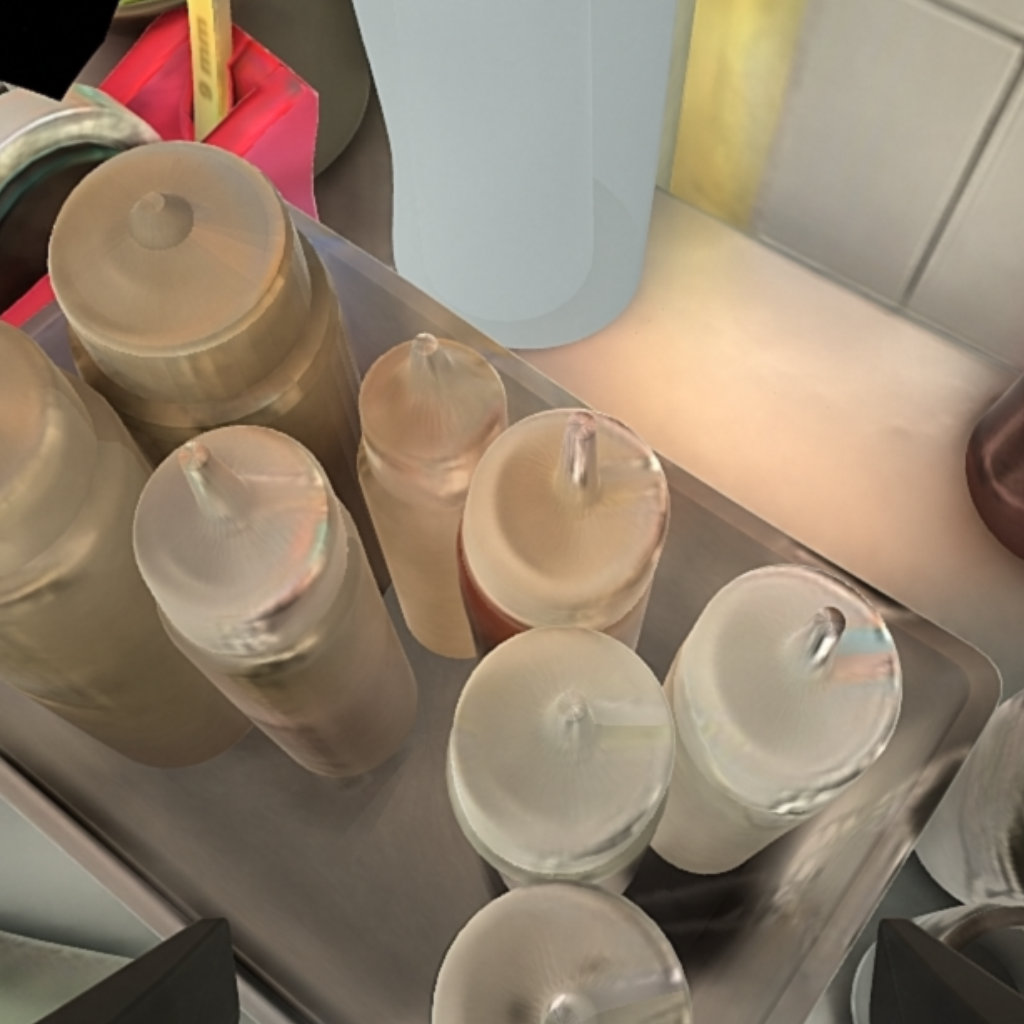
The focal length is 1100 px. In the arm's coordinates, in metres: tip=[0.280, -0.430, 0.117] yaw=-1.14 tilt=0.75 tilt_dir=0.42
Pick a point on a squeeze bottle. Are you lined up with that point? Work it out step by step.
Squeeze bottle: pixel (599, 988)
Where the gripper would land if it went straight down: (555, 984)
Offset right in the image ≈ 0.007 m
Offset up in the image ≈ -0.001 m
Image right, in the arm's axes = (cos(yaw), sin(yaw)) = (cos(-1.14), sin(-1.14)) = (0.418, -0.909)
Image up, in the arm's axes = (-sin(yaw), cos(yaw)) = (0.909, 0.418)
Move = offset right × image right + offset up × image up = 0.007 × (0.418, -0.909) + (-0.001) × (0.909, 0.418) = (0.002, -0.007) m
Goal = tip + move = (0.280, -0.430) + (0.002, -0.007) = (0.282, -0.437) m
Distance to move = √(0.002² + (-0.007)²) = 0.007 m
Lined up (within 0.02 m)? 0.007 < 0.02, so yes
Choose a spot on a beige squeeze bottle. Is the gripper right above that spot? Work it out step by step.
Beige squeeze bottle: pixel (205, 524)
Where the gripper would land if it went straight down: (555, 984)
Offset right in the image ≈ -0.074 m
Offset up in the image ≈ 0.088 m
Image right, in the arm's axes = (cos(yaw), sin(yaw)) = (cos(-1.14), sin(-1.14)) = (0.418, -0.909)
Image up, in the arm's axes = (-sin(yaw), cos(yaw)) = (0.909, 0.418)
Move = offset right × image right + offset up × image up = -0.074 × (0.418, -0.909) + 0.088 × (0.909, 0.418) = (0.049, 0.104) m
Goal = tip + move = (0.280, -0.430) + (0.049, 0.104) = (0.329, -0.326) m
Distance to move = √(0.049² + 0.104²) = 0.115 m
Lined up (within 0.02 m)? 0.115 ≥ 0.02, so no
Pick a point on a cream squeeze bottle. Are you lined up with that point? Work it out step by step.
Cream squeeze bottle: pixel (808, 687)
Where the gripper would land if it went straight down: (555, 984)
Offset right in the image ≈ 0.049 m
Offset up in the image ≈ 0.054 m
Image right, in the arm's axes = (cos(yaw), sin(yaw)) = (cos(-1.14), sin(-1.14)) = (0.418, -0.909)
Image up, in the arm's axes = (-sin(yaw), cos(yaw)) = (0.909, 0.418)
Move = offset right × image right + offset up × image up = 0.049 × (0.418, -0.909) + 0.054 × (0.909, 0.418) = (0.070, -0.022) m
Goal = tip + move = (0.280, -0.430) + (0.070, -0.022) = (0.350, -0.452) m
Distance to move = √(0.070² + (-0.022)²) = 0.073 m
Lined up (within 0.02 m)? 0.073 ≥ 0.02, so no
